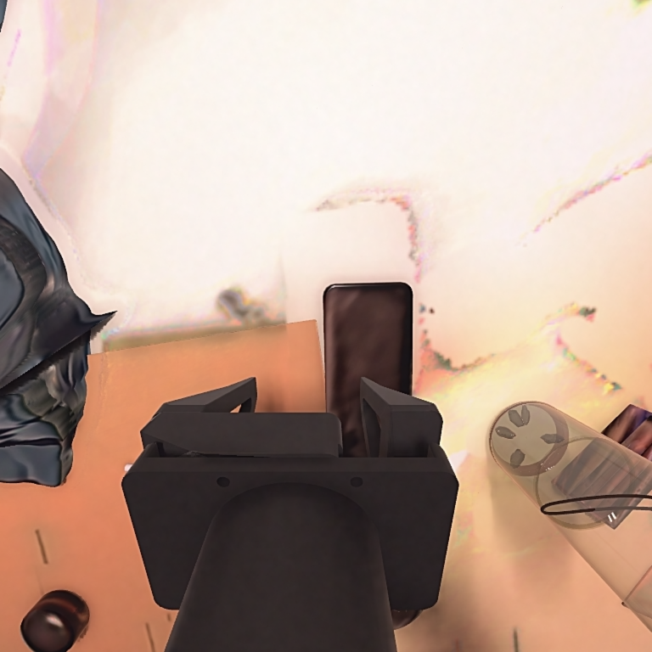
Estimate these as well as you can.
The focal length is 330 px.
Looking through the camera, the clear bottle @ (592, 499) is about 19 centimeters away.
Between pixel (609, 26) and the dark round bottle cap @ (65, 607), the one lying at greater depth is the dark round bottle cap @ (65, 607).
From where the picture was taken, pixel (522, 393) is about 31 centimeters away.
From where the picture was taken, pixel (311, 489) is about 10 centimeters away.
